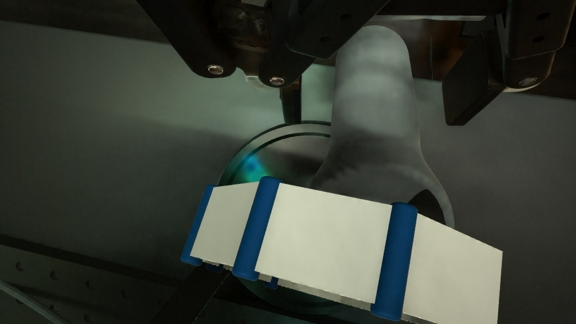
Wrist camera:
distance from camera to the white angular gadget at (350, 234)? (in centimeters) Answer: About 7.8 cm.
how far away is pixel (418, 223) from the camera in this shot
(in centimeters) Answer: About 7.8 cm.
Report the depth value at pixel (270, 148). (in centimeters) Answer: About 20.9 cm.
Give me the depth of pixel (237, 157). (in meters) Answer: About 0.210 m.
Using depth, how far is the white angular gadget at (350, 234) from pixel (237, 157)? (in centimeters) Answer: About 14.0 cm.
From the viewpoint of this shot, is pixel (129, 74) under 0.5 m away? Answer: Yes.
